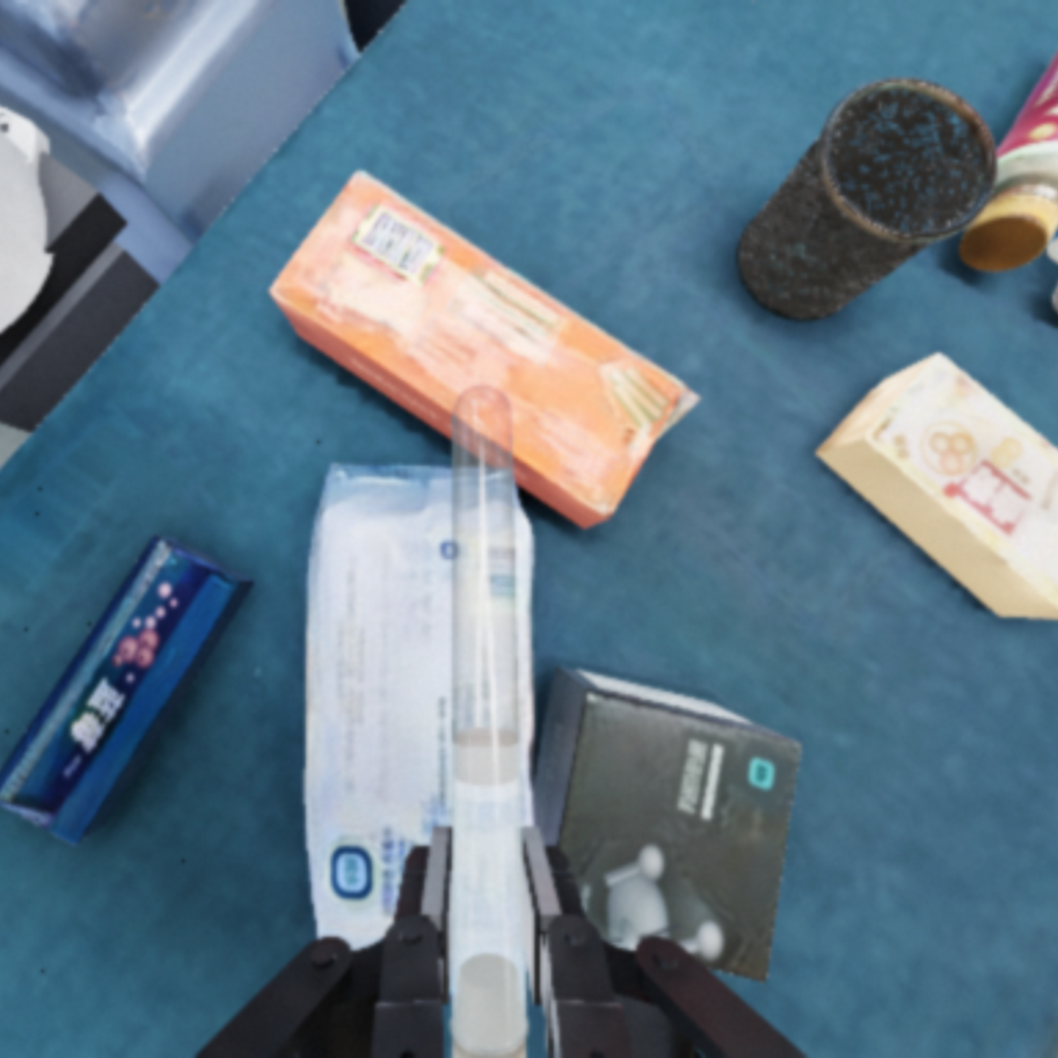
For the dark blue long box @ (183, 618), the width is 6.2 cm.
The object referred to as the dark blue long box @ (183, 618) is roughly 16.7 cm long.
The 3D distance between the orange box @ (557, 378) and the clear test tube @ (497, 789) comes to 20.6 cm.
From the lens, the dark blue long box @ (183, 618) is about 28.3 cm away.
